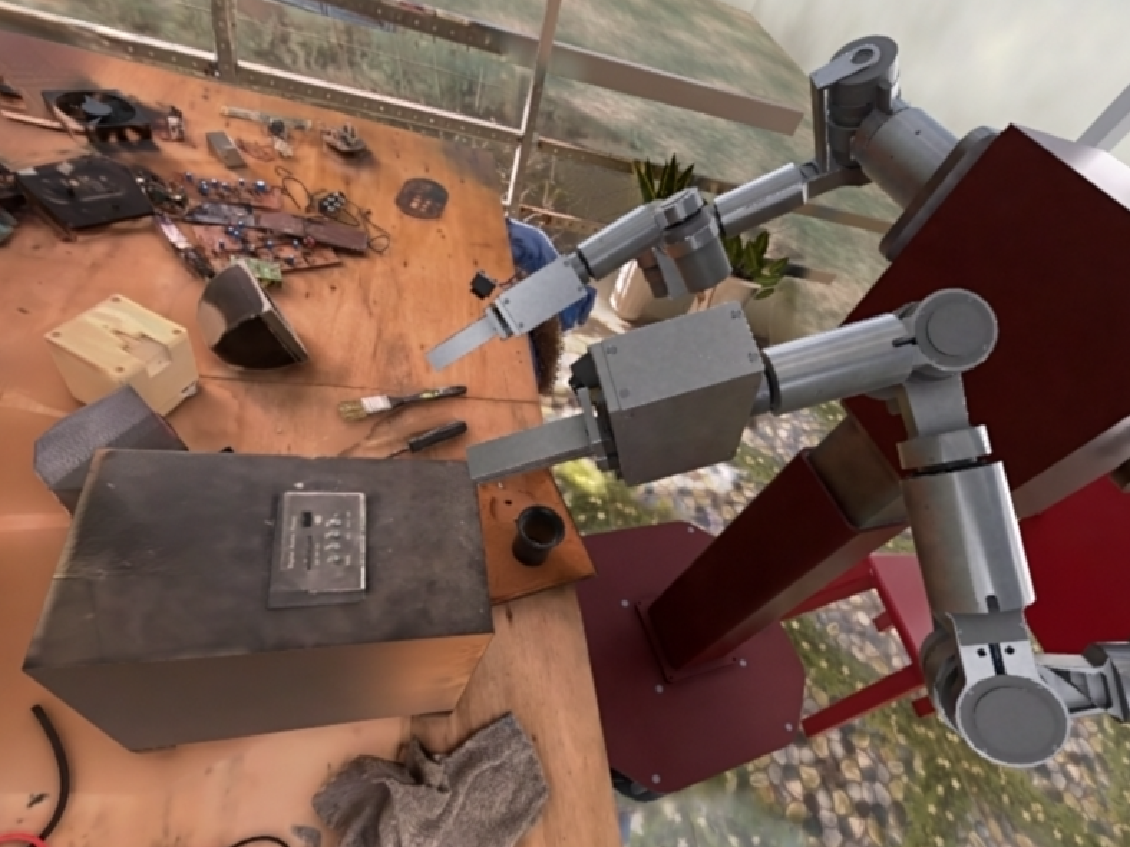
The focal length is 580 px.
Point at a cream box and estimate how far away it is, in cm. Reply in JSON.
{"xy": [151, 344], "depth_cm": 62.5}
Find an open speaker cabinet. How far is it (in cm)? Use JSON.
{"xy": [320, 628], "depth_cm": 36.5}
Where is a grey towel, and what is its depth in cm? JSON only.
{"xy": [387, 826], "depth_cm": 47.6}
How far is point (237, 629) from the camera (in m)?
0.349
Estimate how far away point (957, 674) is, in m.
0.408
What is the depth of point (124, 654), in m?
0.324
